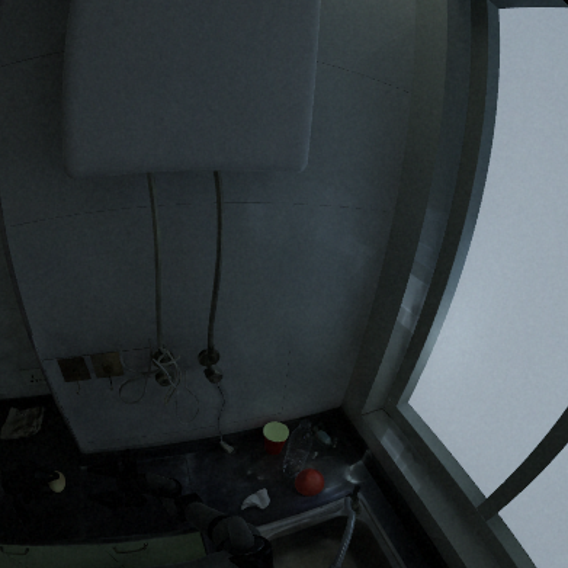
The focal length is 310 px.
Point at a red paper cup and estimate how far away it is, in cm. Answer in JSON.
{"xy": [272, 442], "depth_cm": 85.0}
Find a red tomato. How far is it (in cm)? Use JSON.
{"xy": [310, 481], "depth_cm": 75.2}
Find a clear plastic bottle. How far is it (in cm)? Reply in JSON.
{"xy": [301, 442], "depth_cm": 73.3}
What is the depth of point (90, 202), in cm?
46.1
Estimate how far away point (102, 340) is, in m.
0.610
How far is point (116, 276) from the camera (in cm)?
55.0
